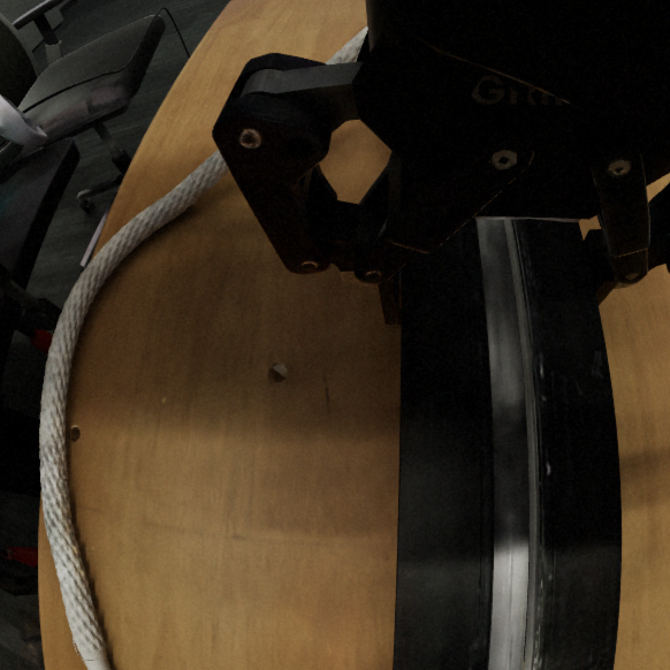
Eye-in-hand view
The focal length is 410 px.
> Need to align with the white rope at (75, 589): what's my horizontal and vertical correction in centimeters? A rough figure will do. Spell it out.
Twenty centimetres to the left, fourteen centimetres down.
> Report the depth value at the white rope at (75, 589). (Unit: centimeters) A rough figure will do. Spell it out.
Thirteen centimetres.
